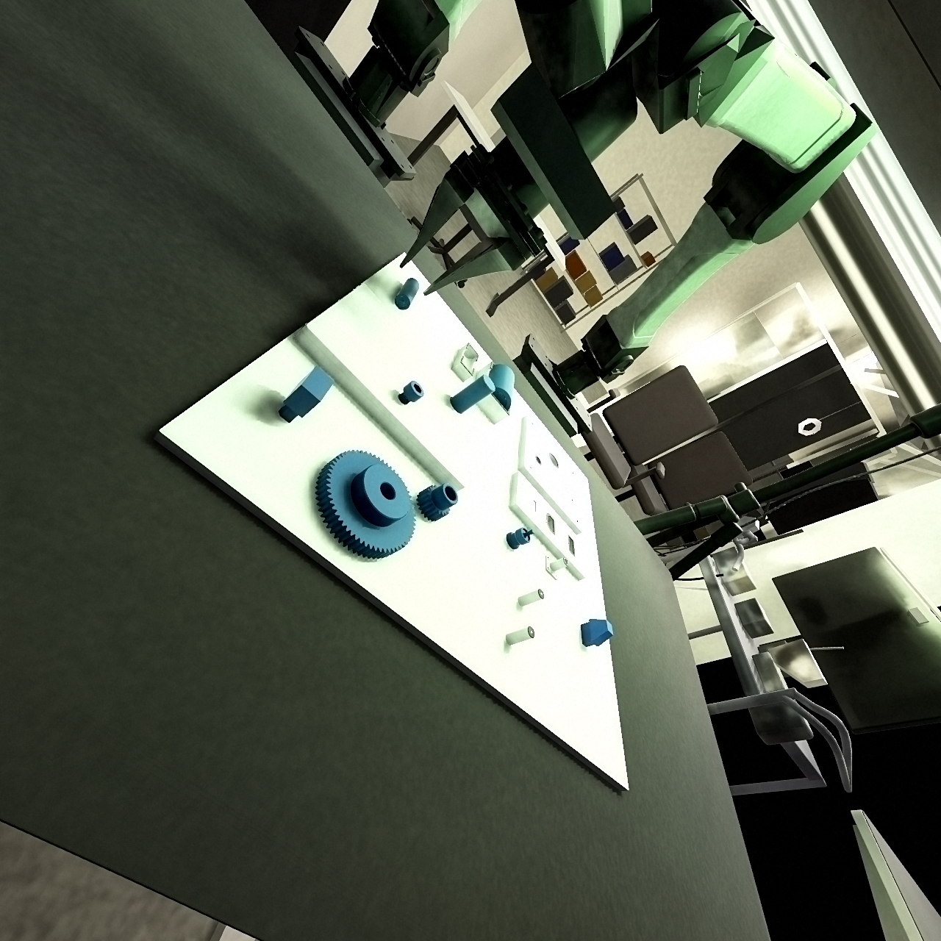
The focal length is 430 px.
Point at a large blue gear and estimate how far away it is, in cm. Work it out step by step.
Location: (381, 508)
Opposite edges: (333, 458), (396, 552)
Span in the image = sqrt((396 - 333)^2 + (552 - 458)^2) = 113 px
Real span ≈ 6.0 cm
Depth = focal length * real span / span in the image = 430 * 6.0 / 113 = 22.8 cm
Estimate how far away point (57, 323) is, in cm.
16.8
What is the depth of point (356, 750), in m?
0.182
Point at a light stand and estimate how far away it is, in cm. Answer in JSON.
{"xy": [722, 506], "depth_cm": 73.0}
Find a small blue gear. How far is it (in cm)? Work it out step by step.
Location: (441, 503)
Opposite edges: (421, 510), (455, 490)
Span in the image = sqrt((455 - 421)^2 + (510 - 490)^2) = 39 px
Real span ≈ 2.6 cm
Depth = focal length * real span / span in the image = 430 * 2.6 / 39 = 28.7 cm
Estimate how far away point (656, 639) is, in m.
0.553
